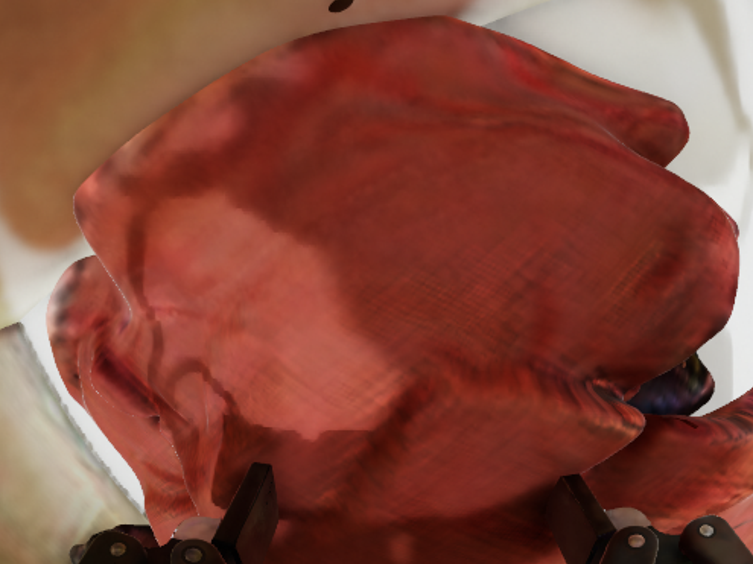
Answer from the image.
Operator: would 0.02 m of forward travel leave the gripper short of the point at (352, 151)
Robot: no
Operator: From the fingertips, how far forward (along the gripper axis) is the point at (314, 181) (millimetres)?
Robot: 6 mm
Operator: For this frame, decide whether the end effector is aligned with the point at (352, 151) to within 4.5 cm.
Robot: no
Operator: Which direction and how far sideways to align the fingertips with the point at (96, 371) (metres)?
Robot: left: 0.130 m
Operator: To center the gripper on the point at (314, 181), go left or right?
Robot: left
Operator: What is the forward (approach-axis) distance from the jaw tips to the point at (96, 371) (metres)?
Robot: 0.007 m
